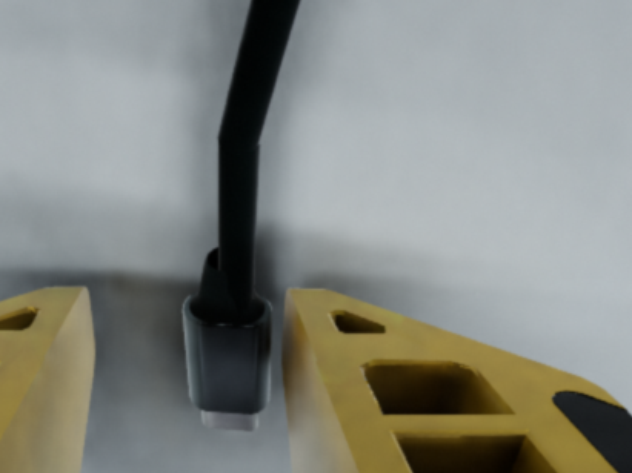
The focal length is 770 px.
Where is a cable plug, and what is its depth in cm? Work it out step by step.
Pixel: (226, 387)
Edge pixels: (184, 339), (270, 339)
Size in pixels = 270 - 184 = 86 px
Real size ~ 1.1 cm
Depth = focal length * real size / size in pixels = 770 * 1.1 / 86 = 9.8 cm
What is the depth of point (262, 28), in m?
0.068
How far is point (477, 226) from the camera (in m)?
0.093
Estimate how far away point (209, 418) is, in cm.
11.1
